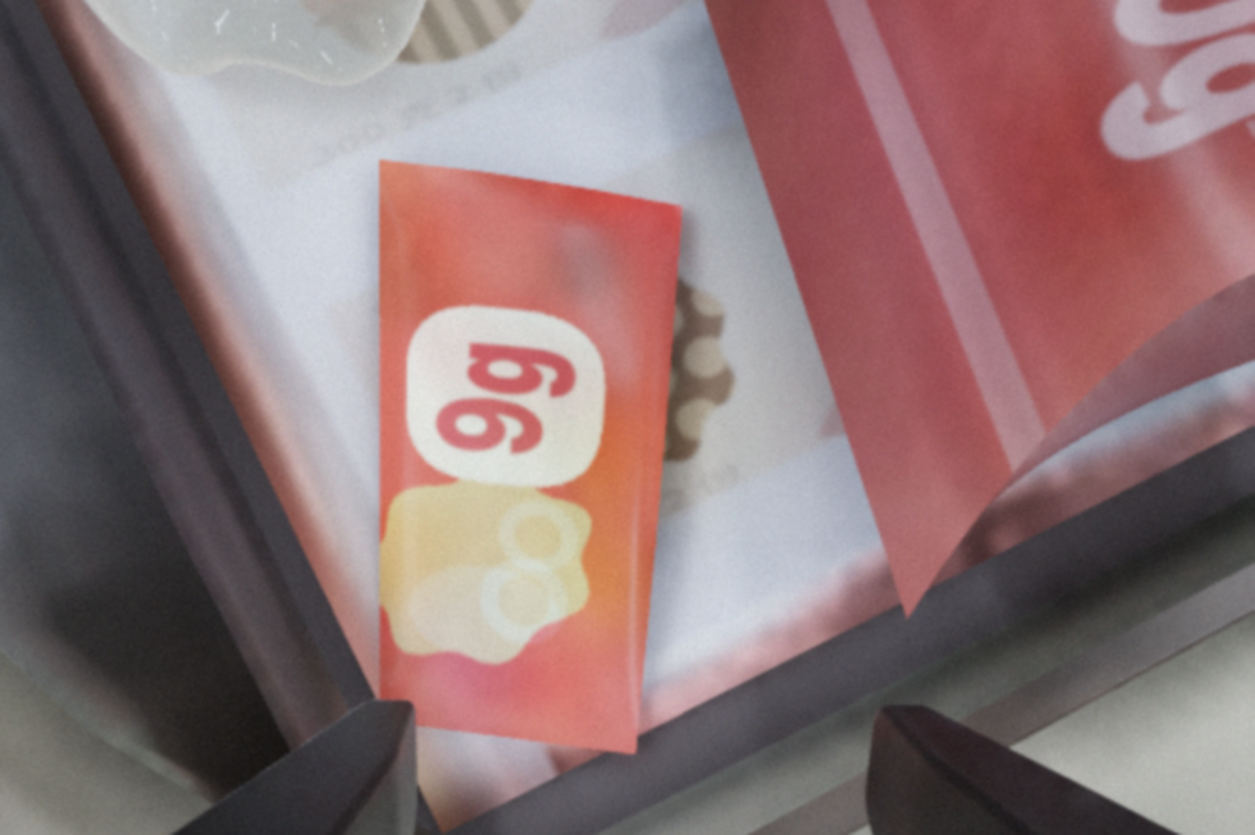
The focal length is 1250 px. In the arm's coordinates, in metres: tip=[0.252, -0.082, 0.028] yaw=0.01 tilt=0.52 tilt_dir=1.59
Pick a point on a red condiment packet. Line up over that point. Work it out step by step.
Red condiment packet: at (550, 280)
Going straight down, the gripper lands at: (601, 754)
Gap right in the image ≈ -0.008 m
Gap up in the image ≈ 0.067 m
Image right, in the arm's axes = (cos(yaw), sin(yaw)) = (cos(0.01), sin(0.01)) = (1.000, 0.010)
Image up, in the arm's axes = (-sin(yaw), cos(yaw)) = (-0.010, 1.000)
Move = gap right * image right + gap up * image up = -0.008 * (1.000, 0.010) + 0.067 * (-0.010, 1.000) = (-0.009, 0.067) m
New position = tip + move = (0.252, -0.082) + (-0.009, 0.067) = (0.243, -0.015) m
Distance to move = sqrt((-0.009)^2 + 0.067^2) = 0.068 m
Lined up already (within 0.02 m)? 0.068 >= 0.02, so no
